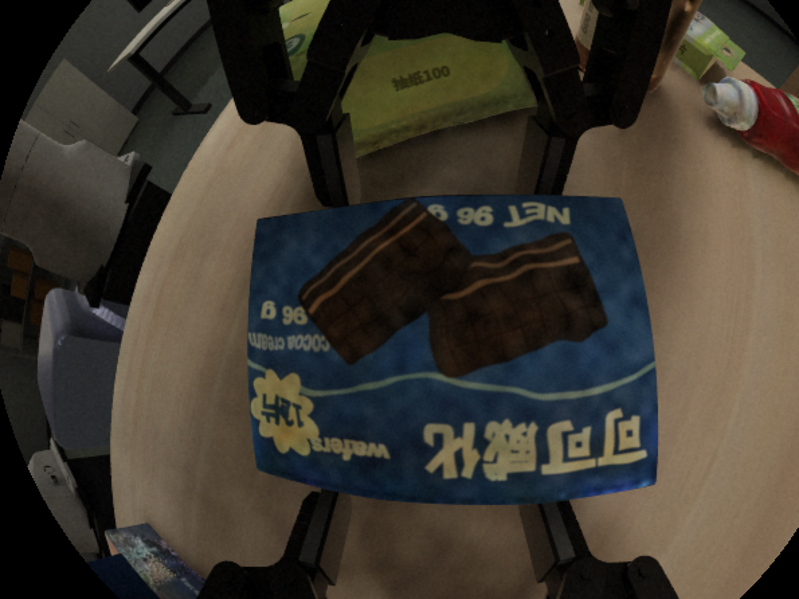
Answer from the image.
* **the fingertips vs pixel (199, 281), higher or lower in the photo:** Lower
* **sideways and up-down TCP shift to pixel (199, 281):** Left 0.157 meters; up 0.060 meters
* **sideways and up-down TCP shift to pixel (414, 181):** Left 0.010 meters; up 0.112 meters
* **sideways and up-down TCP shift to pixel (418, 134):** Left 0.009 meters; up 0.140 meters
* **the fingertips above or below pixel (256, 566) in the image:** Above
